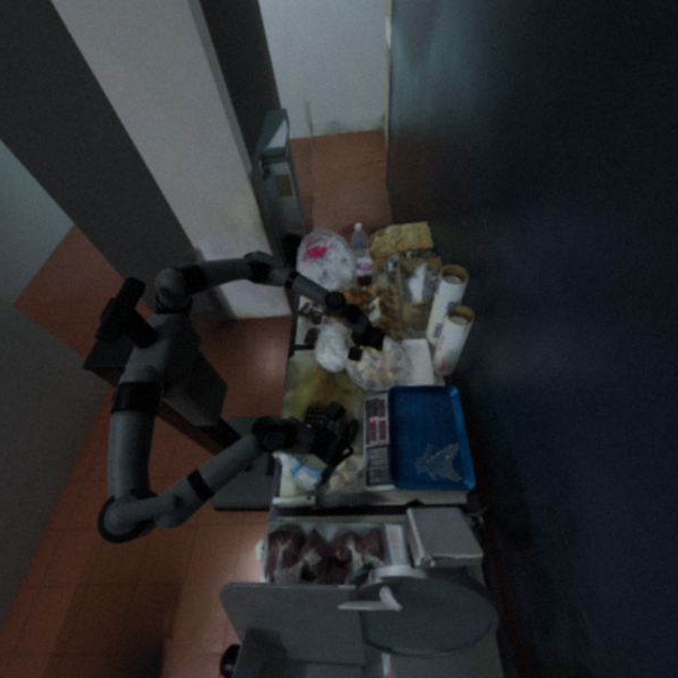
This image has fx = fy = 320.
<question>How far does the grey metal machine located at <315, 640> lie from the point of view of this shot (metres)? Roughly is fine.</question>
<answer>around 0.66 m</answer>
<question>How far does the blue tray located at <437, 415> lie from the point of view of this shot (metres)? Roughly is fine.</question>
<answer>around 1.03 m</answer>
<question>How far does the spot at <522, 484> lie from the point of view of this shot (metres)? Roughly is fine.</question>
<answer>around 0.74 m</answer>
<question>How far does the spot at <274, 592> lie from the point of view of this shot (metres)? Roughly is fine.</question>
<answer>around 0.59 m</answer>
<question>How far does the spot at <144, 504> lie from the point of view of this shot (metres)? Roughly is fine.</question>
<answer>around 0.58 m</answer>
<question>How far does the spot at <629, 284> lie from the point of view of this shot (metres)? Roughly is fine.</question>
<answer>around 0.41 m</answer>
